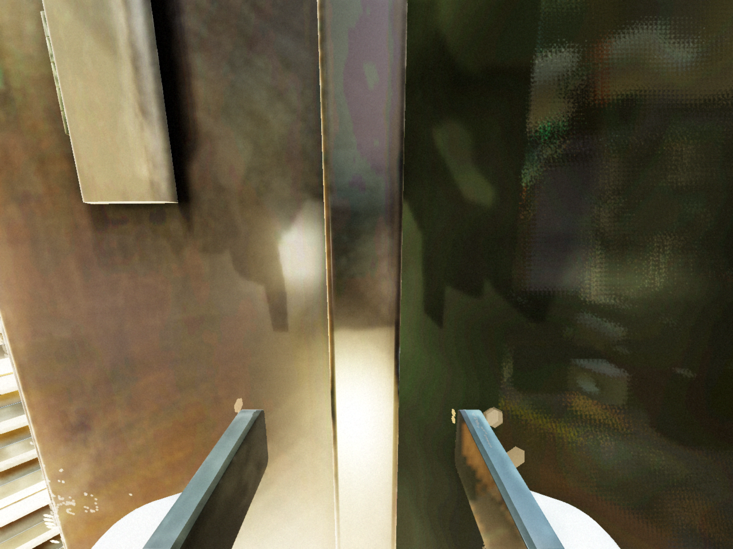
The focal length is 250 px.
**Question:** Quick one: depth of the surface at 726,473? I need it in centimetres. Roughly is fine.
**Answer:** 6 cm.

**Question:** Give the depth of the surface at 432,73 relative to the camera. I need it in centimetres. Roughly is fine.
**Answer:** 10 cm.

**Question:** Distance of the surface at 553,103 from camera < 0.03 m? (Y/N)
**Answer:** N.

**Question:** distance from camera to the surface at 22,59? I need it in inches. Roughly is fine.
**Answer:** 4 in.

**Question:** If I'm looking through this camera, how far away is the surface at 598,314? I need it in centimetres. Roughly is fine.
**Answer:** 8 cm.

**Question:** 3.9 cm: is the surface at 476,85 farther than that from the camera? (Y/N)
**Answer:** Y.

